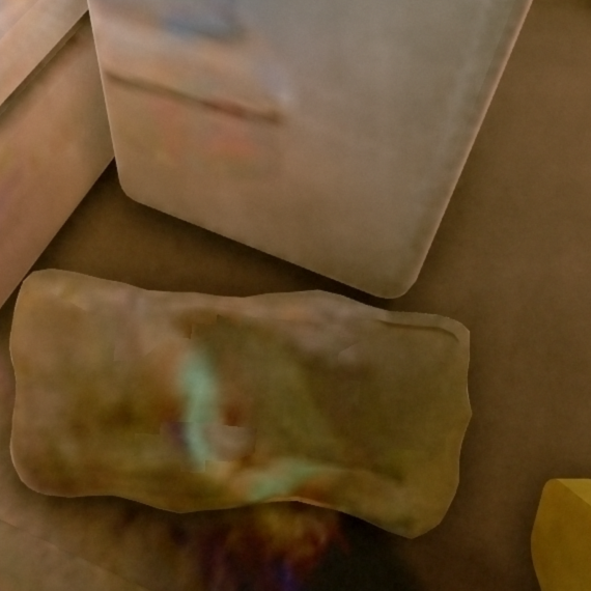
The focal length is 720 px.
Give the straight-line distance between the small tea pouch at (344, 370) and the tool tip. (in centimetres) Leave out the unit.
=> 2.5
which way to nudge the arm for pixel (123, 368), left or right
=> left
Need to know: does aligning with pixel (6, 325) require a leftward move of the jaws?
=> Yes
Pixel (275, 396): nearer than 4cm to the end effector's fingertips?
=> Yes
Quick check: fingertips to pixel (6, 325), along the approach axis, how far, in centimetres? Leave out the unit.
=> 3.9
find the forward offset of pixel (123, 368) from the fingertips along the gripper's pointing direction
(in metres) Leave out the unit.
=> 0.013
